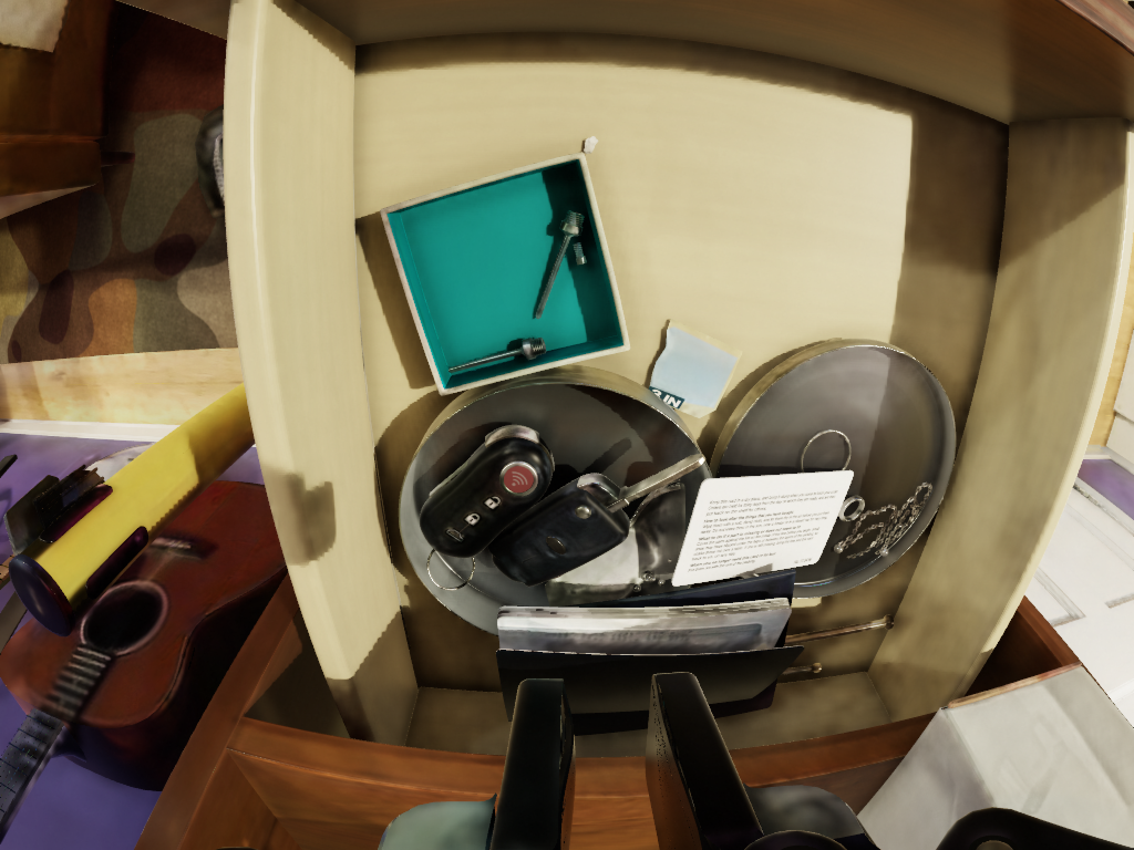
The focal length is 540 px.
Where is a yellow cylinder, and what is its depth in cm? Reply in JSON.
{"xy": [78, 536], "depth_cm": 25.6}
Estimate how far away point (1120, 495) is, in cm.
102.5
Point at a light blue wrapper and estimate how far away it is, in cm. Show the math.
Location: (701, 373)
Edges: (673, 408), (707, 335)
Size in pixels = sqrt((707 - 673)**2 + (408 - 335)**2) = 81 px
Physical size ~ 3.2 cm
Depth = focal length * physical size / size in pixels = 540 * 3.2 / 81 = 21.3 cm
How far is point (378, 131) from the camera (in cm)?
17.3
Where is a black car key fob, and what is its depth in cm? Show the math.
Location: (503, 490)
Edges: (448, 475), (506, 526)
Size in pixels = sqrt((506 - 448)**2 + (526 - 475)**2) = 77 px
Physical size ~ 3.1 cm
Depth = focal length * physical size / size in pixels = 540 * 3.1 / 77 = 21.7 cm
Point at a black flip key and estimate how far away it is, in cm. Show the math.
Location: (575, 507)
Edges: (579, 477), (619, 544)
Size in pixels = sqrt((619 - 579)**2 + (544 - 477)**2) = 78 px
Physical size ~ 3.2 cm
Depth = focal length * physical size / size in pixels = 540 * 3.2 / 78 = 22.2 cm
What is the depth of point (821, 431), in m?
0.219
